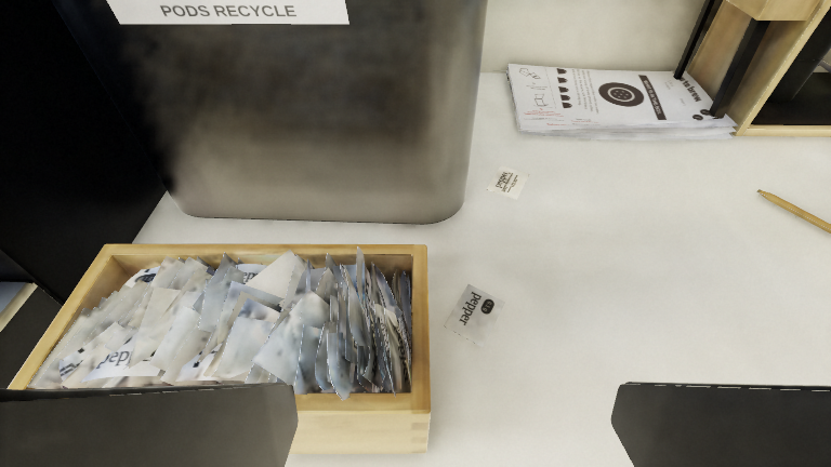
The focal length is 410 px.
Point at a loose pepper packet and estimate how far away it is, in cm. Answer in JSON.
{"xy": [472, 306], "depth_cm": 26.5}
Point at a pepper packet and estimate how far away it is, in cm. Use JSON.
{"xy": [107, 369], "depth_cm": 17.6}
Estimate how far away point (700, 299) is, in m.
0.27
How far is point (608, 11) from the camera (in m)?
0.43
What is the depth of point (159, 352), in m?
0.18
